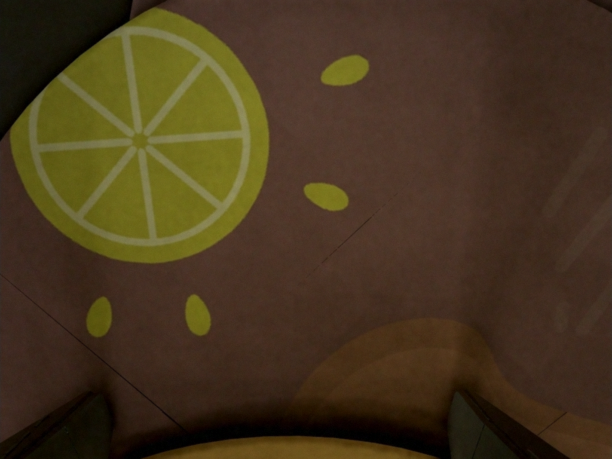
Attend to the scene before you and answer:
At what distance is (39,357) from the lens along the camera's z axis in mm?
127

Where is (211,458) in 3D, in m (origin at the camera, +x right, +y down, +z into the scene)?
(-0.017, 0.042, 0.129)

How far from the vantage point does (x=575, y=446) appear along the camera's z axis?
0.435 ft

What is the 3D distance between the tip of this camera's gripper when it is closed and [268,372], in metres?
0.006

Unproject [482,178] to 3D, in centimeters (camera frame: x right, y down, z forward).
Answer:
(2.9, -0.9, 11.7)

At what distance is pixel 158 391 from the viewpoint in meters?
0.13

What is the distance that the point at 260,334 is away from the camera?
0.413 ft

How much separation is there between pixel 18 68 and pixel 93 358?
2.07 inches

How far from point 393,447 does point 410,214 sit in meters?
0.04

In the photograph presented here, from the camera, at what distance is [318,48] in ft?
0.36

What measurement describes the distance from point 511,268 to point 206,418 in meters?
0.06

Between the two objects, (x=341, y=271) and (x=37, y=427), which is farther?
(x=341, y=271)

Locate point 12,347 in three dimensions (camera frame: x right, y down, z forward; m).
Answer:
(-0.053, 0.021, 0.127)

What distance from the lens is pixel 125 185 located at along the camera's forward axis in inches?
4.64

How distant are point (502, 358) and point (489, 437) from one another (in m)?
0.03

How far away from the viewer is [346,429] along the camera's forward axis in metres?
0.13

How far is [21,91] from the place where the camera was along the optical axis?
0.12 meters

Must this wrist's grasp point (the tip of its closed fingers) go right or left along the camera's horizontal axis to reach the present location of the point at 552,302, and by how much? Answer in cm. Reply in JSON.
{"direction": "right", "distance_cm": 4.9}

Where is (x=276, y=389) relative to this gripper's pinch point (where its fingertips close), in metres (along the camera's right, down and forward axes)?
(0.000, 0.003, 0.006)

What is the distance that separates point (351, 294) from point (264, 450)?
33 mm

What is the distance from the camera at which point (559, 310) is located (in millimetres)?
124

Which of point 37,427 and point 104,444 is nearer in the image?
point 37,427
